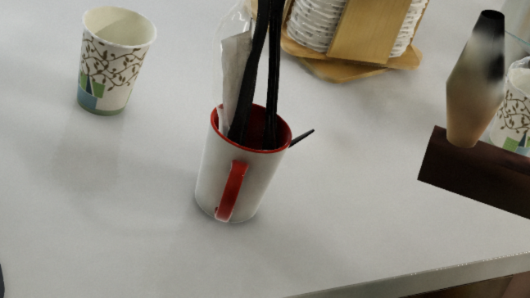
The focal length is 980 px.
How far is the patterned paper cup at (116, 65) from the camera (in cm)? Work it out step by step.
Physical span ≈ 13.1 cm
Opposite edges: (113, 115), (120, 6)
Span in pixels = sqrt((120 - 113)^2 + (115 - 6)^2) = 109 px
Depth = focal length * physical span / span in pixels = 980 * 13.1 / 109 = 117.8 cm
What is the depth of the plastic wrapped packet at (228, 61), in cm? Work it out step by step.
Physical span ≈ 3.7 cm
Opposite edges: (212, 56), (245, 66)
Span in pixels = sqrt((245 - 212)^2 + (66 - 56)^2) = 34 px
Depth = focal length * physical span / span in pixels = 980 * 3.7 / 34 = 106.6 cm
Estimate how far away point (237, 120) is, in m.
1.060
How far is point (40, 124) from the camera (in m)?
1.131
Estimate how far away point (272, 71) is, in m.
1.077
